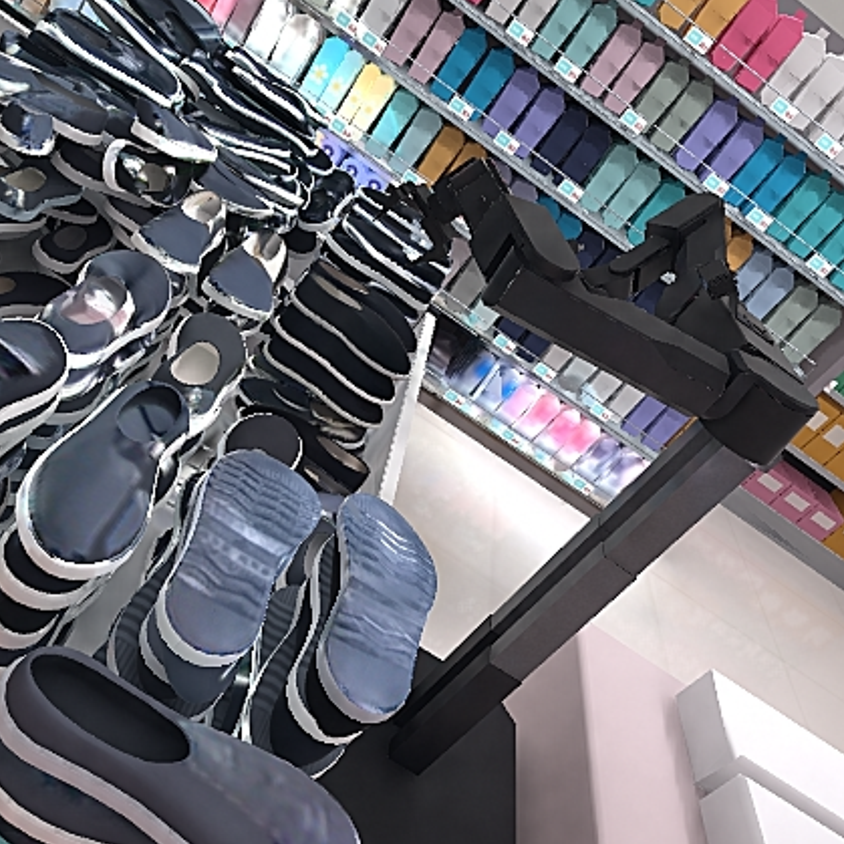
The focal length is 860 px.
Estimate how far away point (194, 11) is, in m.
1.709
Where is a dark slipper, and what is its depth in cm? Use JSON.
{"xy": [59, 726], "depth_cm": 51.5}
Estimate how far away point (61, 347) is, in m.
0.793
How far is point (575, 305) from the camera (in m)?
1.119
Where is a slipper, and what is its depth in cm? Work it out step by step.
Location: (369, 262)
Edge pixels: (326, 235), (428, 304)
Apparent span = sqrt((428 - 326)^2 + (304 - 235)^2) = 123 px
Real span ≈ 25.5 cm
Distance = focal length * real span / apparent span = 860 * 25.5 / 123 = 178.3 cm
